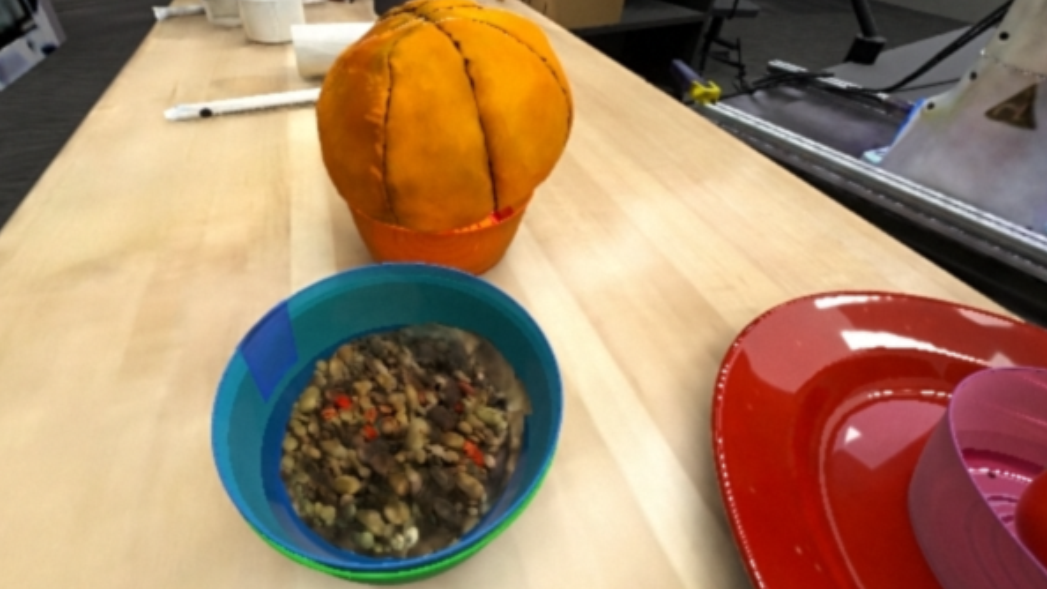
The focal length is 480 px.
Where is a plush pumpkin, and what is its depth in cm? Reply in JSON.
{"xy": [390, 150], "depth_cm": 20.8}
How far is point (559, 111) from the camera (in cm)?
22.7
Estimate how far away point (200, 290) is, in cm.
27.1
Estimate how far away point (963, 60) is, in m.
0.910
